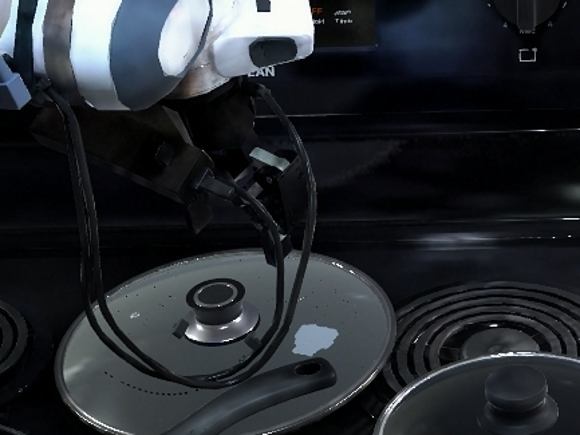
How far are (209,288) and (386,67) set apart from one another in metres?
0.227

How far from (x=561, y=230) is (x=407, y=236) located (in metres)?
0.125

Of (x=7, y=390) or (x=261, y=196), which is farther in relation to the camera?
(x=7, y=390)

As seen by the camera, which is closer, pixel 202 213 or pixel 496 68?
pixel 202 213

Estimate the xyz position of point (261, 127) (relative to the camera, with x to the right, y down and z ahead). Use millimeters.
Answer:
(-23, -73, 2200)

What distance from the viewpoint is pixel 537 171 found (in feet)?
7.159

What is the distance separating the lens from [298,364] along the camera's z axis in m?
1.905

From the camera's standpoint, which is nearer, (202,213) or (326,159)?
(202,213)

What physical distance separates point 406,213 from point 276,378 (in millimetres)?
359

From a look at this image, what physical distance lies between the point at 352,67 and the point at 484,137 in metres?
0.124

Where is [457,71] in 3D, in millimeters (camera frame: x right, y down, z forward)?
(131, -114, 2126)

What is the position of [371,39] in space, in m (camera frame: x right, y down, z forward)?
(0.064, -0.140, 2.129)

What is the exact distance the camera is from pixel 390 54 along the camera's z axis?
6.982 feet

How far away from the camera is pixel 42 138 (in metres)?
1.788

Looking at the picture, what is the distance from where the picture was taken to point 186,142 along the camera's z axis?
173.4 cm

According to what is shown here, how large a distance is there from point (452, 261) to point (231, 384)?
0.473 meters

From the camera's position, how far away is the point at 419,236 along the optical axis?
7.234 feet

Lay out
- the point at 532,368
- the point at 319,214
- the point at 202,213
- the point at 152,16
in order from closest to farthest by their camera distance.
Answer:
the point at 152,16, the point at 532,368, the point at 202,213, the point at 319,214

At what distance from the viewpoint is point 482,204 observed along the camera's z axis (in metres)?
2.203

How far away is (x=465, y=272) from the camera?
85.55 inches

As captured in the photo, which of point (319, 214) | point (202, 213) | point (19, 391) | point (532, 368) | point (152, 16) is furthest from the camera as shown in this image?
point (319, 214)

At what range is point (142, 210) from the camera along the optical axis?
2.237m

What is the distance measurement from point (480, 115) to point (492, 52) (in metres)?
0.082
